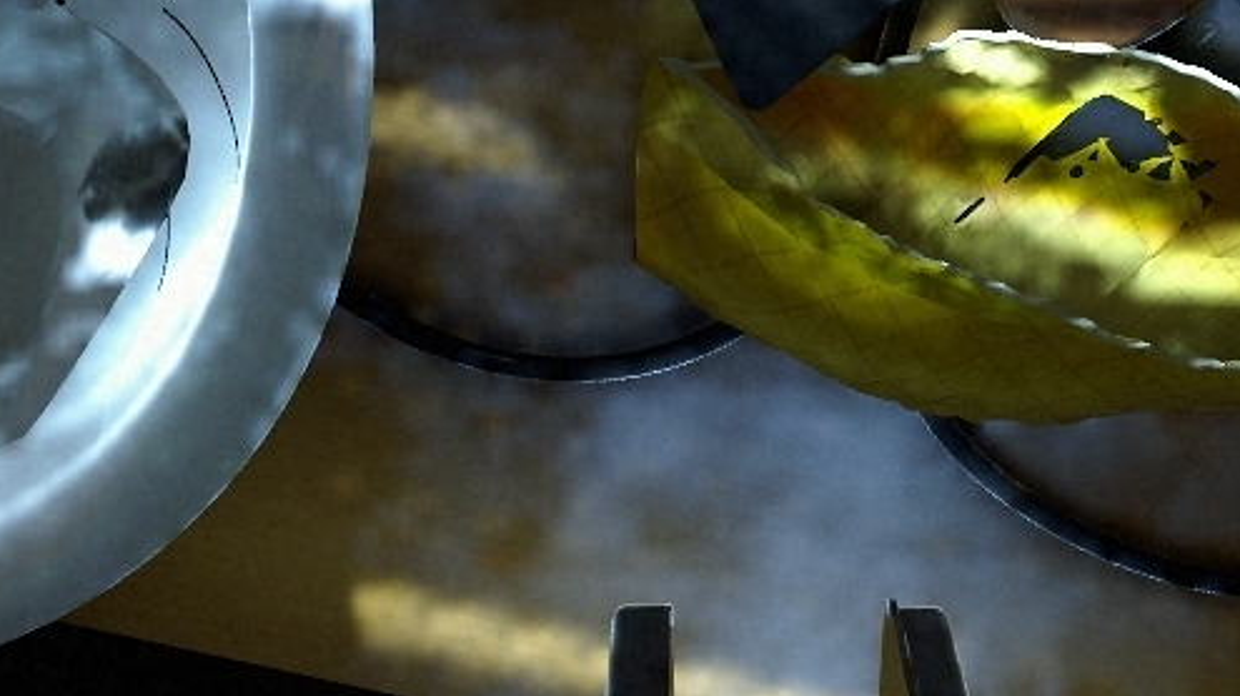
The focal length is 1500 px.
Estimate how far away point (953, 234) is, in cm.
38.4
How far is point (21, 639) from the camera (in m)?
1.366
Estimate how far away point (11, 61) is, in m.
0.286
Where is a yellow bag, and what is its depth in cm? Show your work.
Position in the image: (852, 281)
Edge pixels: (1058, 422), (1075, 45)
Apparent size = sqrt((1075 - 1058)^2 + (422 - 45)^2) = 377 px
Actual size ≈ 9.8 cm
Depth = focal length * actual size / apparent size = 1500 * 9.8 / 377 = 39.0 cm
